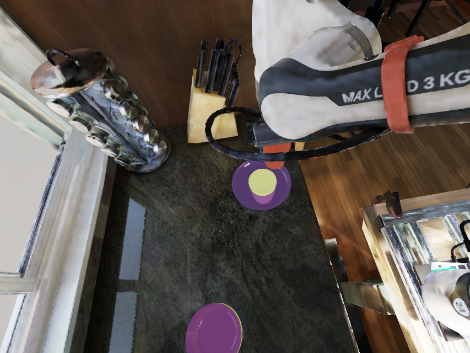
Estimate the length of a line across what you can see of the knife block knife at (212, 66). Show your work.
True size ~ 12.3 cm
Edges: (208, 93), (216, 49)
Size in the image = sqrt((216 - 208)**2 + (93 - 49)**2) = 45 px
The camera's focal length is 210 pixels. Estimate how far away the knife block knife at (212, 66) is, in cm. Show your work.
Depth = focal length * true size / size in the image = 210 * 12.3 / 45 = 57.4 cm
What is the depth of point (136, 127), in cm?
57.4
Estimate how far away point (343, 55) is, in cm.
22.7
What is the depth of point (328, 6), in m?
0.239
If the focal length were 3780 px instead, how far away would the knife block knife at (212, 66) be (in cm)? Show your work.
Depth = focal length * true size / size in the image = 3780 * 12.3 / 45 = 1033.2 cm
